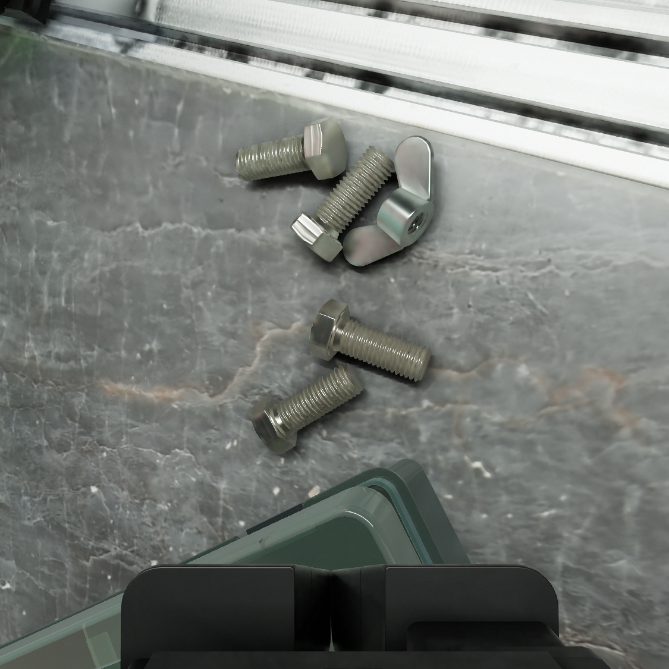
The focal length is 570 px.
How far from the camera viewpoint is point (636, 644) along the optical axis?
0.674 ft

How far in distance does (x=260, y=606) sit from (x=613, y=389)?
16.4 cm

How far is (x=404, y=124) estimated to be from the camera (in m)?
0.240

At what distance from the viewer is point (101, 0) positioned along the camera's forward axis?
306 mm

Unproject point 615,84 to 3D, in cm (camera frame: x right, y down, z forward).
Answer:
(10.2, -9.1, 21.3)

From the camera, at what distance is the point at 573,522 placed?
214 millimetres

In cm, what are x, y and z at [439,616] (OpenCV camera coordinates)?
(1.7, 4.7, 9.4)

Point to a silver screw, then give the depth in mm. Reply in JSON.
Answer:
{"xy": [307, 153], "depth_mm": 230}

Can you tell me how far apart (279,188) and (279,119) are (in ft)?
0.102

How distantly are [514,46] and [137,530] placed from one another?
28.2 cm

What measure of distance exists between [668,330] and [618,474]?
0.178 ft

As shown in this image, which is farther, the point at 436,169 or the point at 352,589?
the point at 436,169

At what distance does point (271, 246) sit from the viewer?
10.35 inches

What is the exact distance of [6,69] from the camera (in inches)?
13.02

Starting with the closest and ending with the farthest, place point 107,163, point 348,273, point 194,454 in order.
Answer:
point 348,273, point 194,454, point 107,163

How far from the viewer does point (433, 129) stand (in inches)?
9.36

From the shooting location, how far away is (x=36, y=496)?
0.318 meters

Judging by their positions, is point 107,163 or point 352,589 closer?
point 352,589
